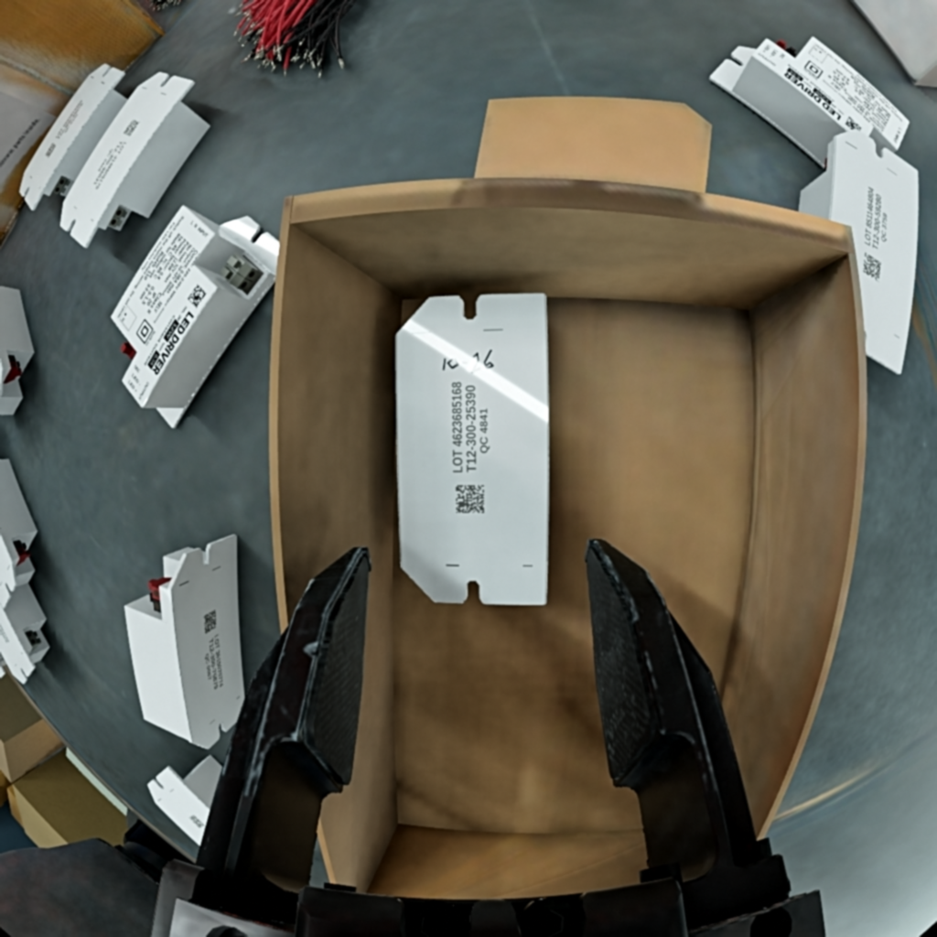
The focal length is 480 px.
I need to line up with the spot at column 682, row 577. How far sideways?
A: left: 6.9 cm
B: right: 6.9 cm
B
I need to line up with the spot at column 763, row 476. How far sideways?
A: right: 8.8 cm
B: left: 8.8 cm
A
I need to line up with the spot at column 755, row 254. How far sideways?
A: left: 6.3 cm
B: right: 6.3 cm
B
Distance the end effector must still advance to draw even with the spot at column 755, row 254?
A: 2.3 cm
B: 1.3 cm
C: 4.1 cm
D: 0.7 cm
A
Looking down the gripper's axis, how far ahead of the tips is the spot at column 763, row 476?
A: 4.8 cm
B: 2.5 cm
C: 9.1 cm
D: 1.3 cm
B
How far in the gripper's pointing direction does the spot at column 682, row 577 lie beyond the fingertips?
A: 1.9 cm
B: 8.6 cm
C: 4.0 cm
A
